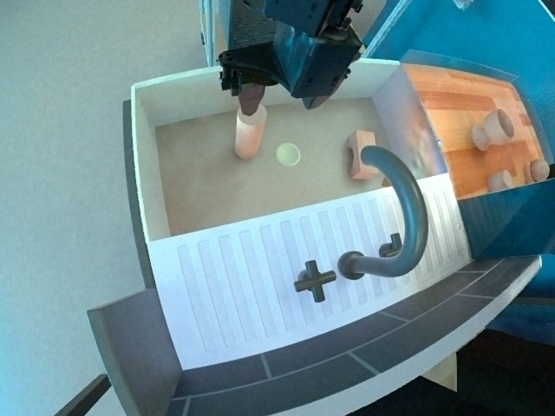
Prompt: Let me know the depth of the wooden ball seen at (539, 168). Use centimeters. Roughly is fine.
Response: The wooden ball seen at (539, 168) sits about 28 centimeters away.

Prompt: which is nearer, the spot at (5, 175) or the wooden goblet cup seen at (495, 122)
Response: The wooden goblet cup seen at (495, 122), I think.

Prompt: Tell me: the spot at (24, 157) or the tall wooden cylinder seen at (252, 127), which is nearer the camera?
Response: Going with the tall wooden cylinder seen at (252, 127).

Prompt: Compare the depth of the spot at (390, 321) and the spot at (35, 370); which is closer to the camera?
Response: The spot at (390, 321) is nearer the lens.

Prompt: Work out how much farther the spot at (18, 285) lies from the camera than the spot at (280, 45) does. Use centimeters. Roughly is fine.
Response: The spot at (18, 285) is 43 centimeters farther back.

Prompt: How far does the camera sit from the spot at (55, 220) (centimeters)? Roughly is fine.
Response: 64 centimeters.

Prompt: Please estimate how far the tall wooden cylinder seen at (252, 127) lies from the spot at (35, 370). Use centimeters. Roughly is fine.
Response: I get 112 centimeters.

